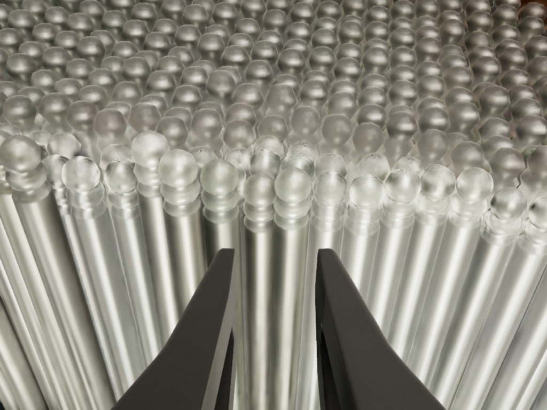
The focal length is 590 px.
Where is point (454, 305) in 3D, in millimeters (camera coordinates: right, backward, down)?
(55, -180, 31)

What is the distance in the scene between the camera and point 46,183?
0.144 meters

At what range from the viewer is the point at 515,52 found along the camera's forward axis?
7.82 inches

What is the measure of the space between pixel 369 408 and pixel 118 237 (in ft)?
0.345

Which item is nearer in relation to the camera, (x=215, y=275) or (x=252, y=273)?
(x=215, y=275)

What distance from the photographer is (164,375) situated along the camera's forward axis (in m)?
0.080

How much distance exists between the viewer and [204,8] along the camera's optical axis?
208 millimetres

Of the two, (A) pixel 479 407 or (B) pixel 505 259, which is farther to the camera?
(A) pixel 479 407

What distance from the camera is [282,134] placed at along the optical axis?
171mm

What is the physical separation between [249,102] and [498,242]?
0.263 feet

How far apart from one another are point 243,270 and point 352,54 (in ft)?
0.265

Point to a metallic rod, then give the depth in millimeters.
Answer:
(283, 369), 194 millimeters

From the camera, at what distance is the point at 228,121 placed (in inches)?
6.70

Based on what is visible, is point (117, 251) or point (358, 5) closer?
point (117, 251)

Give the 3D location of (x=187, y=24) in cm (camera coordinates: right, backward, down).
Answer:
(-3.0, -20.7, -6.3)

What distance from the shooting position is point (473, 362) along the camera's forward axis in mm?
197

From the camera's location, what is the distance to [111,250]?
0.533 feet

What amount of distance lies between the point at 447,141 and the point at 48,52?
12.5cm
